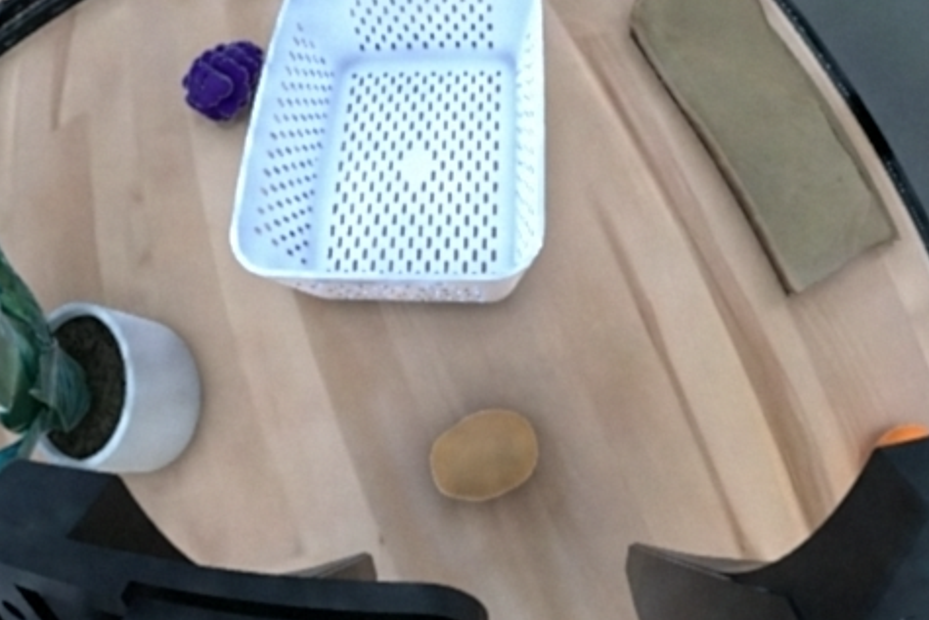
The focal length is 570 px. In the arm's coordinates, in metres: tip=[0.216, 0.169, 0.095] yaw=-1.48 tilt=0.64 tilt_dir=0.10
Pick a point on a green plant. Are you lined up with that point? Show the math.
Green plant: pixel (135, 413)
Spot straight below the gripper: (501, 496)
Offset right in the image ≈ -0.187 m
Offset up in the image ≈ 0.043 m
Image right, in the arm's axes = (cos(yaw), sin(yaw)) = (cos(-1.48), sin(-1.48)) = (0.091, -0.996)
Image up, in the arm's axes = (-sin(yaw), cos(yaw)) = (0.996, 0.091)
Move = offset right · image right + offset up · image up = -0.187 · (0.091, -0.996) + 0.043 · (0.996, 0.091) = (0.026, 0.190) m
New position = tip + move = (0.216, 0.169) + (0.026, 0.190) = (0.242, 0.359) m
Distance to move = √(0.026² + 0.190²) = 0.192 m
Lined up (within 0.02 m)? 0.192 ≥ 0.02, so no
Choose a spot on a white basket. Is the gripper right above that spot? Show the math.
White basket: pixel (523, 177)
Spot straight below the gripper: (501, 496)
Offset right in the image ≈ 0.019 m
Offset up in the image ≈ 0.175 m
Image right, in the arm's axes = (cos(yaw), sin(yaw)) = (cos(-1.48), sin(-1.48)) = (0.091, -0.996)
Image up, in the arm's axes = (-sin(yaw), cos(yaw)) = (0.996, 0.091)
Move = offset right · image right + offset up · image up = 0.019 · (0.091, -0.996) + 0.175 · (0.996, 0.091) = (0.176, -0.003) m
New position = tip + move = (0.216, 0.169) + (0.176, -0.003) = (0.392, 0.166) m
Distance to move = √(0.176² + (-0.003)²) = 0.176 m
Lined up (within 0.02 m)? 0.176 ≥ 0.02, so no
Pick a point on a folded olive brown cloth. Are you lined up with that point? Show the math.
Folded olive brown cloth: pixel (742, 100)
Spot straight below the gripper: (501, 496)
Offset right in the image ≈ 0.177 m
Offset up in the image ≈ 0.245 m
Image right, in the arm's axes = (cos(yaw), sin(yaw)) = (cos(-1.48), sin(-1.48)) = (0.091, -0.996)
Image up, in the arm's axes = (-sin(yaw), cos(yaw)) = (0.996, 0.091)
Move = offset right · image right + offset up · image up = 0.177 · (0.091, -0.996) + 0.245 · (0.996, 0.091) = (0.260, -0.154) m
New position = tip + move = (0.216, 0.169) + (0.260, -0.154) = (0.476, 0.015) m
Distance to move = √(0.260² + (-0.154)²) = 0.302 m
Lined up (within 0.02 m)? 0.302 ≥ 0.02, so no
